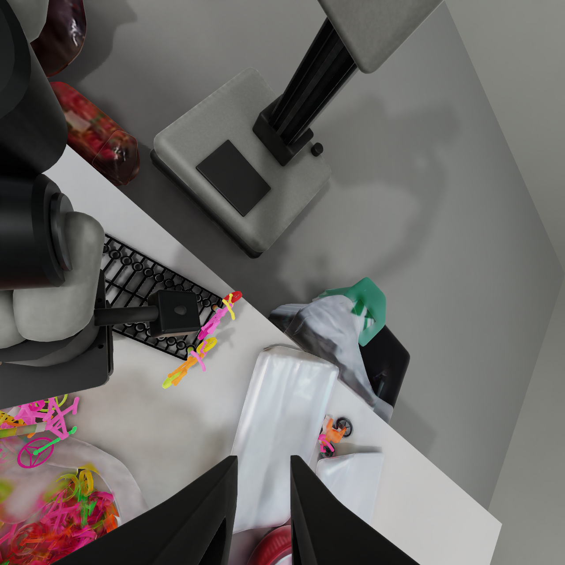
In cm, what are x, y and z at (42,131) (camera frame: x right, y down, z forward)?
(-10.2, -6.5, 9.8)

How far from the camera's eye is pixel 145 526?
0.115 ft

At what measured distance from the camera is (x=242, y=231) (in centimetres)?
77.4

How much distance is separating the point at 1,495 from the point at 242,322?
31.9 cm

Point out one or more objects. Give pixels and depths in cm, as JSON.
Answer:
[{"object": "black grid tray", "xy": [143, 280], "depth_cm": 32.0}, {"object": "pink toy bicycle", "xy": [26, 429], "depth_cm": 25.1}]

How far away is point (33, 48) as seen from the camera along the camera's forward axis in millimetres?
618

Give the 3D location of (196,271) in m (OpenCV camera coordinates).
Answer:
(-0.132, -0.017, 0.355)

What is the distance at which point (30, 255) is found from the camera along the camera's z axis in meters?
0.100

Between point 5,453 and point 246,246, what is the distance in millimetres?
701

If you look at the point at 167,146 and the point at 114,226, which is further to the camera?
the point at 167,146

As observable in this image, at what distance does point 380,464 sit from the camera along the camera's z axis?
485 millimetres

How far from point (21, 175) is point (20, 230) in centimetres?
2.8

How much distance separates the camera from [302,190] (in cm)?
85.4

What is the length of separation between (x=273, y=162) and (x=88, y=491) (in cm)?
87.6

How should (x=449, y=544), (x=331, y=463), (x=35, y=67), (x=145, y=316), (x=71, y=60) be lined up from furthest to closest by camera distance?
(x=71, y=60), (x=449, y=544), (x=331, y=463), (x=145, y=316), (x=35, y=67)

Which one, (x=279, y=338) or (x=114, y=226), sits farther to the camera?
(x=279, y=338)

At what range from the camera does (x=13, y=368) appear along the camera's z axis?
0.538 ft

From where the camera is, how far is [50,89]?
0.101 meters
